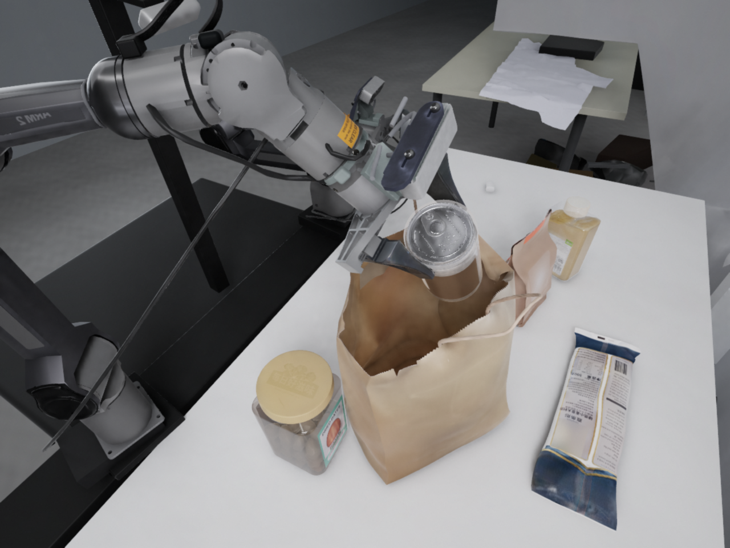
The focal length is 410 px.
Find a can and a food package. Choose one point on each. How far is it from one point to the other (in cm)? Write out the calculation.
Can: at (428, 240), depth ≈ 40.5 cm
Food package: at (580, 462), depth ≈ 53.3 cm
Offset in the image plane ≈ 35.2 cm
Depth offset = 53.3 - 40.5 = 12.8 cm
Distance = √(offset in the image plane² + depth offset²) = √(35.2² + 12.8²) = 37.5 cm
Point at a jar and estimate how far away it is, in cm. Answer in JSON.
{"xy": [299, 414], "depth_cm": 46.0}
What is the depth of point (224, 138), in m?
0.914
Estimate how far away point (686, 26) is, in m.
0.967
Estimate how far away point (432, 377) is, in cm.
39.4
